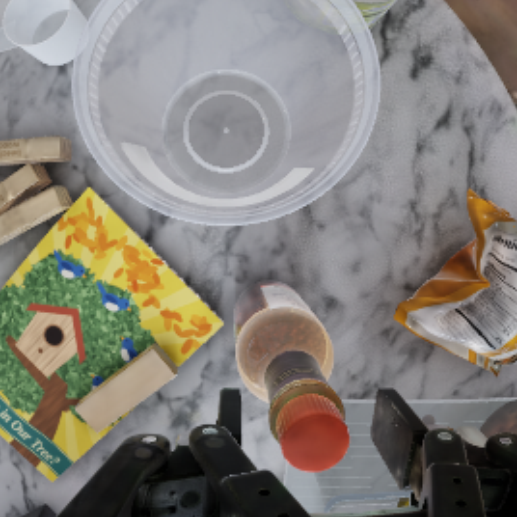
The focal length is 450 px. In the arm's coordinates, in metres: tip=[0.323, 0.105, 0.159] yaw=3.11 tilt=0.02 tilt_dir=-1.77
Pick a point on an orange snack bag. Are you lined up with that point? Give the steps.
Orange snack bag: pixel (479, 296)
Where the gripper would land: (282, 350)
Offset right in the picture ~ 0.135 m
Offset up in the picture ~ 0.026 m
Picture right, in the arm's axes = (cos(yaw), sin(yaw)) = (cos(3.11), sin(3.11)) = (-1.000, 0.032)
Picture up, in the arm's axes = (-sin(yaw), cos(yaw)) = (-0.032, -1.000)
Move = offset right * picture right + offset up * picture up = 0.135 * (-1.000, 0.032) + 0.026 * (-0.032, -1.000) = (-0.136, -0.022) m
New position = tip + move = (0.323, 0.105) + (-0.136, -0.022) = (0.187, 0.083) m
Length of the move = sqrt((-0.136)**2 + (-0.022)**2) = 0.138 m
Lined up (within 0.02 m)? 0.138 >= 0.02, so no
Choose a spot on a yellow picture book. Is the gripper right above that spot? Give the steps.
Yellow picture book: pixel (70, 323)
Where the gripper would land: (282, 350)
Offset right in the picture ~ -0.139 m
Offset up in the picture ~ -0.007 m (as if seen from straight overhead; perspective puts the point's pixel above the landing spot)
Picture right, in the arm's axes = (cos(yaw), sin(yaw)) = (cos(3.11), sin(3.11)) = (-1.000, 0.032)
Picture up, in the arm's axes = (-sin(yaw), cos(yaw)) = (-0.032, -1.000)
Move = offset right * picture right + offset up * picture up = -0.139 * (-1.000, 0.032) + (-0.007) * (-0.032, -1.000) = (0.139, 0.003) m
New position = tip + move = (0.323, 0.105) + (0.139, 0.003) = (0.462, 0.108) m
Length of the move = sqrt(0.139**2 + 0.003**2) = 0.139 m
Lined up (within 0.02 m)? 0.139 >= 0.02, so no
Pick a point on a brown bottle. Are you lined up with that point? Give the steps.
Brown bottle: pixel (265, 352)
Where the gripper would land: (282, 350)
Offset right in the picture ~ -0.013 m
Offset up in the picture ~ 0.010 m
Picture right, in the arm's axes = (cos(yaw), sin(yaw)) = (cos(3.11), sin(3.11)) = (-1.000, 0.032)
Picture up, in the arm's axes = (-sin(yaw), cos(yaw)) = (-0.032, -1.000)
Move = offset right * picture right + offset up * picture up = -0.013 * (-1.000, 0.032) + 0.010 * (-0.032, -1.000) = (0.013, -0.010) m
New position = tip + move = (0.323, 0.105) + (0.013, -0.010) = (0.336, 0.095) m
Length of the move = sqrt(0.013**2 + (-0.010)**2) = 0.016 m
Lined up (within 0.02 m)? 0.016 < 0.02, so yes
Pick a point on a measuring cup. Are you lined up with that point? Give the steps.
Measuring cup: pixel (33, 16)
Where the gripper would land: (282, 350)
Offset right in the picture ~ -0.172 m
Offset up in the picture ~ 0.211 m
Picture right, in the arm's axes = (cos(yaw), sin(yaw)) = (cos(3.11), sin(3.11)) = (-1.000, 0.032)
Picture up, in the arm's axes = (-sin(yaw), cos(yaw)) = (-0.032, -1.000)
Move = offset right * picture right + offset up * picture up = -0.172 * (-1.000, 0.032) + 0.211 * (-0.032, -1.000) = (0.165, -0.217) m
New position = tip + move = (0.323, 0.105) + (0.165, -0.217) = (0.488, -0.112) m
Length of the move = sqrt(0.165**2 + (-0.217)**2) = 0.273 m
Lined up (within 0.02 m)? 0.273 >= 0.02, so no
